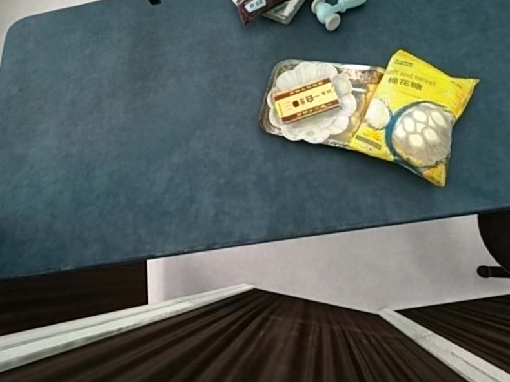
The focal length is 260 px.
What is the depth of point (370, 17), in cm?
58.4
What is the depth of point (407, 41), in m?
0.56
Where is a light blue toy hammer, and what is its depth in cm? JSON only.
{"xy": [330, 19], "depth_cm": 55.5}
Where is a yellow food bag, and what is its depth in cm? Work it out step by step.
Position in the image: (414, 131)
Edge pixels: (371, 99), (451, 130)
Apparent size = √((451 − 371)² + (130 − 99)²) = 86 px
Actual size ≈ 14.6 cm
Distance = focal length × actual size ÷ apparent size = 260 × 14.6 ÷ 86 = 44.1 cm
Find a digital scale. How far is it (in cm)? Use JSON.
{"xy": [290, 6], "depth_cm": 59.7}
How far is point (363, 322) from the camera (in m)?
0.79
